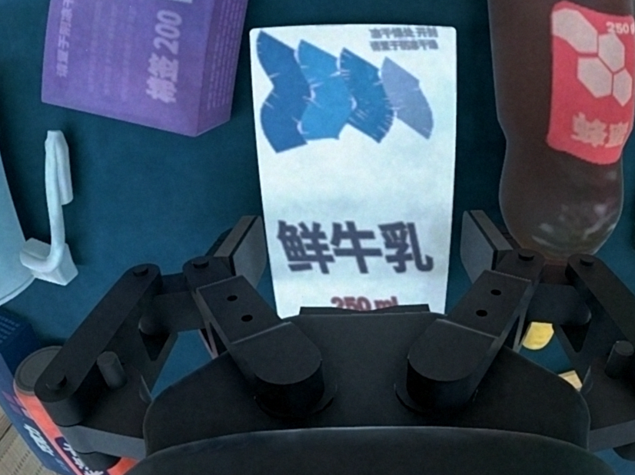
What's the approach-axis offset to the spot at pixel (466, 127) from the fingertips? [inches] Tell me briefly. The spot at pixel (466, 127): 0.6 inches.
What's the offset between my fingertips and the spot at pixel (191, 203), per axis of my own frame? [inches] Reply in plain English. 3.1 inches to the left, 0.3 inches up and 0.5 inches forward from the fingertips.
Exercise: find the lateral displacement from the fingertips to the spot at pixel (466, 127). [inches] Tell me briefly. Best guess: 1.7 inches to the right.
I'm the arm. In my wrist camera, how far is the spot at pixel (466, 127) above or below where I'm pointing? [inches] Answer in a sentence. The spot at pixel (466, 127) is 1.6 inches up.
